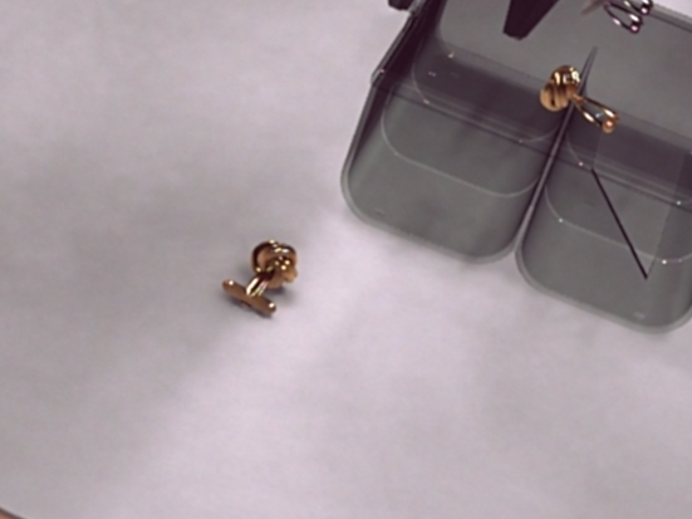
Find the difference in distance from the camera, the silver cufflink at (599, 0) versus the bronze cufflink at (266, 268).
[A] 5.9 inches
[B] 8.9 inches
[C] 13.5 inches
[A] 5.9 inches
the camera and the point at (150, 333) more than 40 inches apart?
[A] No
[B] Yes
[A] No
The point at (555, 334) closer than 70 inches to the lens?
[A] No
[B] Yes
[B] Yes
Looking at this photo, what's the depth of the point at (24, 132)?
[A] 31.6 inches
[B] 56.8 inches
[A] 31.6 inches
Quick one: the point at (99, 14) nearer the lens than the point at (460, 427)?
[A] No
[B] Yes
[A] No
